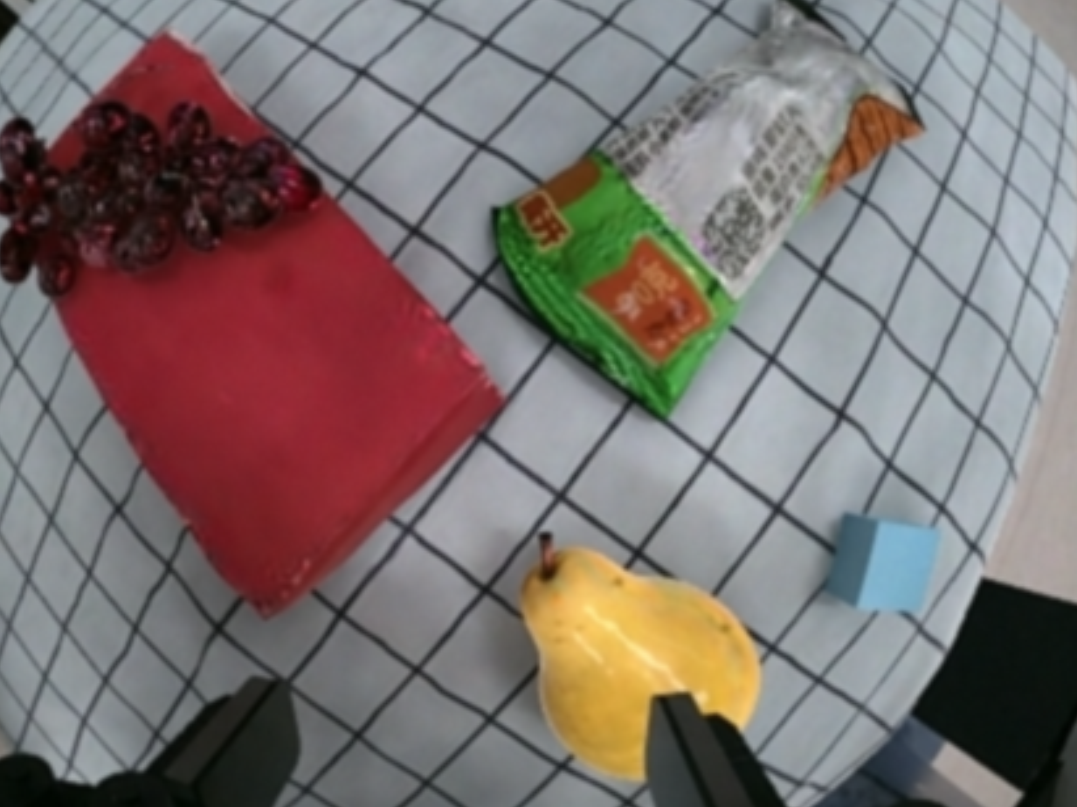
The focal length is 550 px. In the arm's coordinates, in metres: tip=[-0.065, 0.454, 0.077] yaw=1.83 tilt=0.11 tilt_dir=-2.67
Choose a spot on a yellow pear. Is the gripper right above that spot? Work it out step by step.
Yellow pear: pixel (585, 679)
Spot straight below the gripper: (499, 579)
Gap right in the image ~ 0.029 m
Gap up in the image ~ -0.016 m
Image right, in the arm's axes = (cos(yaw), sin(yaw)) = (cos(1.83), sin(1.83)) = (-0.256, 0.967)
Image up, in the arm's axes = (-sin(yaw), cos(yaw)) = (-0.967, -0.256)
Move = gap right * image right + gap up * image up = 0.029 * (-0.256, 0.967) + (-0.016) * (-0.967, -0.256) = (0.008, 0.032) m
Goal = tip + move = (-0.065, 0.454) + (0.008, 0.032) = (-0.057, 0.486) m
Distance to move = sqrt(0.008**2 + 0.032**2) = 0.033 m
Lined up (within 0.02 m)? 0.033 >= 0.02, so no
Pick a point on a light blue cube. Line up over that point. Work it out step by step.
Light blue cube: pixel (879, 564)
Spot straight below the gripper: (499, 579)
Gap right in the image ~ 0.144 m
Gap up in the image ~ 0.004 m
Image right, in the arm's axes = (cos(yaw), sin(yaw)) = (cos(1.83), sin(1.83)) = (-0.256, 0.967)
Image up, in the arm's axes = (-sin(yaw), cos(yaw)) = (-0.967, -0.256)
Move = gap right * image right + gap up * image up = 0.144 * (-0.256, 0.967) + 0.004 * (-0.967, -0.256) = (-0.041, 0.138) m
Goal = tip + move = (-0.065, 0.454) + (-0.041, 0.138) = (-0.106, 0.592) m
Distance to move = sqrt((-0.041)**2 + 0.138**2) = 0.144 m
Lined up to begin with (within 0.02 m)? 0.144 >= 0.02, so no
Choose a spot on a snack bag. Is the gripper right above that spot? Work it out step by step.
Snack bag: pixel (624, 247)
Spot straight below the gripper: (499, 579)
Gap right in the image ~ 0.044 m
Gap up in the image ~ 0.121 m
Image right, in the arm's axes = (cos(yaw), sin(yaw)) = (cos(1.83), sin(1.83)) = (-0.256, 0.967)
Image up, in the arm's axes = (-sin(yaw), cos(yaw)) = (-0.967, -0.256)
Move = gap right * image right + gap up * image up = 0.044 * (-0.256, 0.967) + 0.121 * (-0.967, -0.256) = (-0.128, 0.012) m
Goal = tip + move = (-0.065, 0.454) + (-0.128, 0.012) = (-0.193, 0.466) m
Distance to move = sqrt((-0.128)**2 + 0.012**2) = 0.129 m
Lined up (within 0.02 m)? 0.129 >= 0.02, so no
